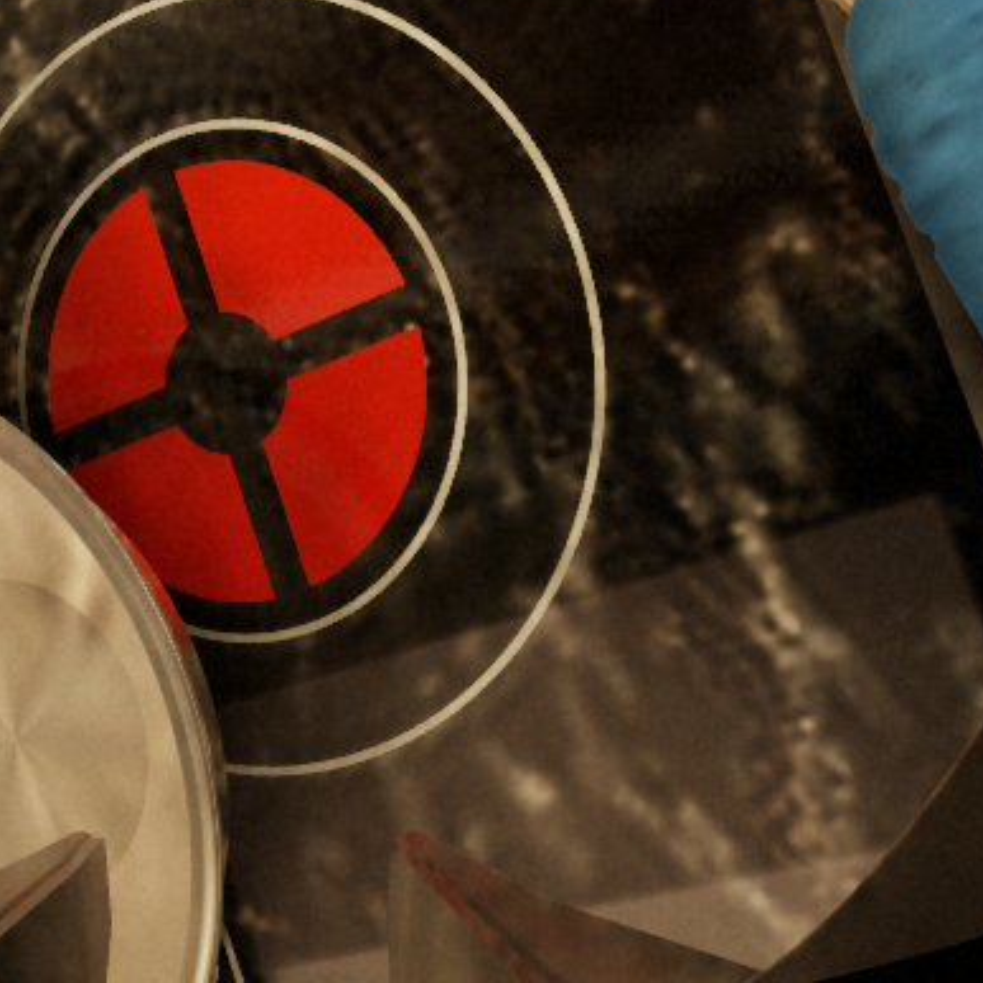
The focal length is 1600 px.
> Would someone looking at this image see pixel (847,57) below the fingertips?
No.
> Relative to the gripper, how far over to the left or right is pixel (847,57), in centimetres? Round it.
It comes to 5 centimetres right.
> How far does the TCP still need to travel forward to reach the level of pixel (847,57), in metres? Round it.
Pixel (847,57) is 0.05 metres ahead.
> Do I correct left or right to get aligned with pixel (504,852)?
Right, judging by the image.
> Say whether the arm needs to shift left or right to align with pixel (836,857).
For pixel (836,857), it's right.
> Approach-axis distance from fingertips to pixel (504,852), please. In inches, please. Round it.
Looks like 1 inch.
